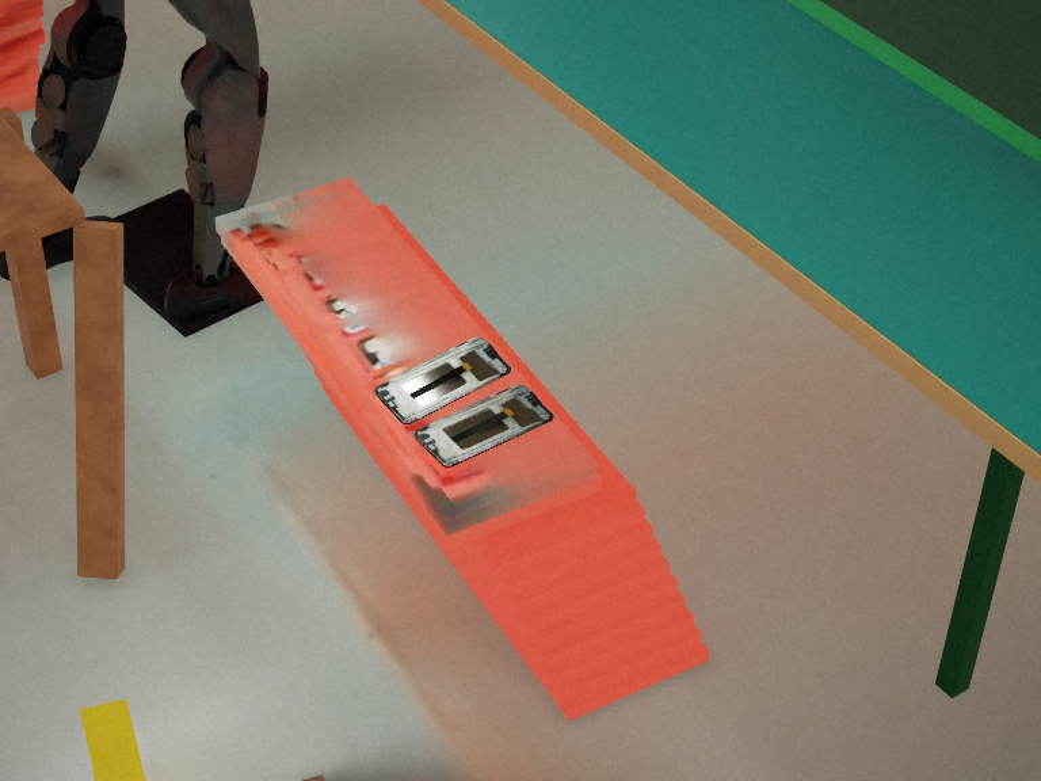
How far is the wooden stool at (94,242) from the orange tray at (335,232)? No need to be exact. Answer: 0.4 m
